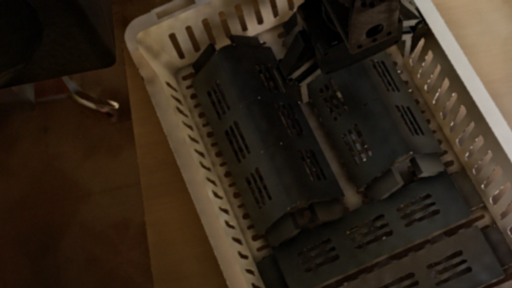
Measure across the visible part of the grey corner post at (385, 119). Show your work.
True span ~ 9.1 cm
Edge pixels: (335, 145), (416, 104)
Span in pixels = sqrt((416 - 335)**2 + (145 - 104)**2) = 91 px
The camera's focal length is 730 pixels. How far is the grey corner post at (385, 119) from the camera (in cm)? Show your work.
Depth = focal length * true span / span in pixels = 730 * 9.1 / 91 = 73.0 cm
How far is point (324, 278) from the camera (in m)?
0.681
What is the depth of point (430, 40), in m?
0.693
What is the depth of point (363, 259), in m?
0.683
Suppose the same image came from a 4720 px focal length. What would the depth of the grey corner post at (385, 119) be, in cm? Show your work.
Depth = focal length * true span / span in pixels = 4720 * 9.1 / 91 = 472.0 cm
